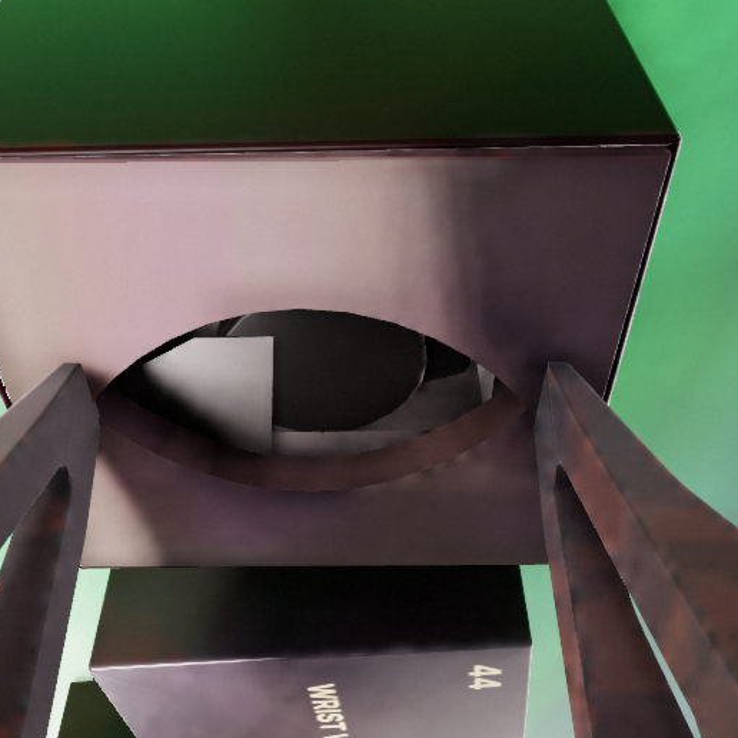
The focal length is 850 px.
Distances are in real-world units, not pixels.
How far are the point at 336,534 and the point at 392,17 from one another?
0.289 ft

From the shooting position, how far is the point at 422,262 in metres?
0.11

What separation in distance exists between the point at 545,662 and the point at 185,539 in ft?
0.76

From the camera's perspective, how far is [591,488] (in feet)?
0.34

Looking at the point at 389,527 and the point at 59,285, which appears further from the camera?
the point at 389,527

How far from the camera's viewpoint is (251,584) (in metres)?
0.20

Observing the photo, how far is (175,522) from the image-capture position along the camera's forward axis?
0.15m

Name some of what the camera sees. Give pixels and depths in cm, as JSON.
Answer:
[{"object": "black box", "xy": [404, 50], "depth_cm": 11.3}]

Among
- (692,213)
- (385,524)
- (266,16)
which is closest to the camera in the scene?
(266,16)

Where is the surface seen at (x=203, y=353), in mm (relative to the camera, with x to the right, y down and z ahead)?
(-26, -2, 133)

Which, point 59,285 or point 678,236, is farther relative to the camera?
point 678,236

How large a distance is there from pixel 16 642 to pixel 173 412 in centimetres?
4.3

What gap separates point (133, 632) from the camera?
7.73 inches

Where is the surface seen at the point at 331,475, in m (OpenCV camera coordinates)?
(-0.007, 0.018, 0.148)

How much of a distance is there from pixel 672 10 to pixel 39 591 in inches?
5.61

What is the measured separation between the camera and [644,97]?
104 mm

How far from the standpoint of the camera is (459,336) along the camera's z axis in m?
0.12

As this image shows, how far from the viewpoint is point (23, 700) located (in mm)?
110
